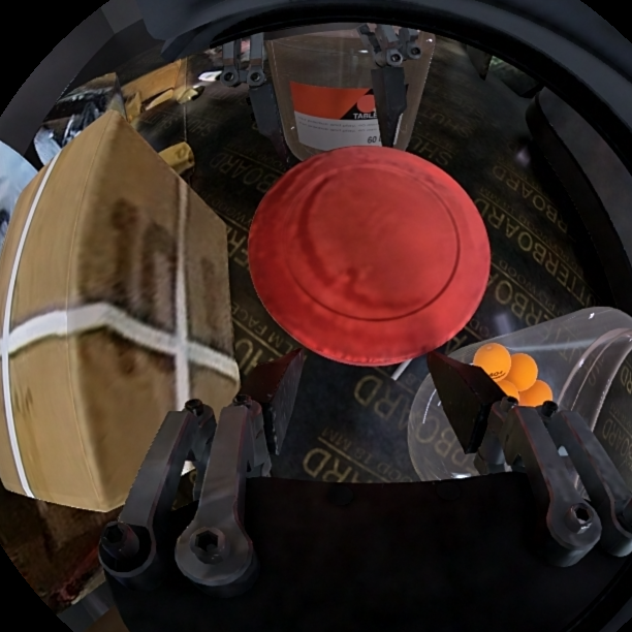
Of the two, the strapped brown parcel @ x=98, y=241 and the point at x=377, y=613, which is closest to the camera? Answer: The point at x=377, y=613.
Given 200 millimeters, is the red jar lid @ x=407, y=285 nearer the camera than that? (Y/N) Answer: Y.
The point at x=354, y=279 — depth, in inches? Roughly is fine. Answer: 5 inches.
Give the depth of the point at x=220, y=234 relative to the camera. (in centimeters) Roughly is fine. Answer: 31 centimeters.
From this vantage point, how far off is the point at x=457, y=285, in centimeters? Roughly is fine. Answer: 12 centimeters.
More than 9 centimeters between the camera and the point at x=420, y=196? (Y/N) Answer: Y.
